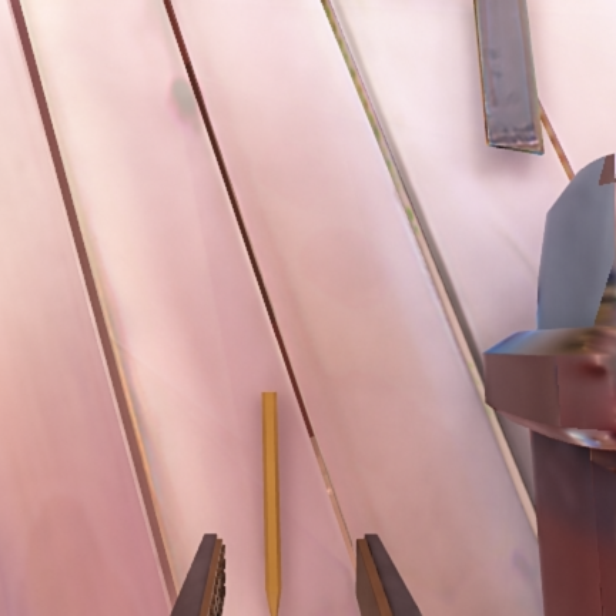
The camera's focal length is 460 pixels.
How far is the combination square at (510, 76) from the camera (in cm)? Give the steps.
Actual size ≈ 2.5 cm
Endpoints: (480, 80), (534, 74)
Size in the image = √((534 − 480)² + (80 − 74)²) = 54 px
Distance from the camera = focal length × actual size ÷ size in the image = 460 × 2.5 ÷ 54 = 21.3 cm
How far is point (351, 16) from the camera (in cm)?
22.3
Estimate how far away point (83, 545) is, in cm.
18.9
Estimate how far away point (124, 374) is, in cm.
19.9
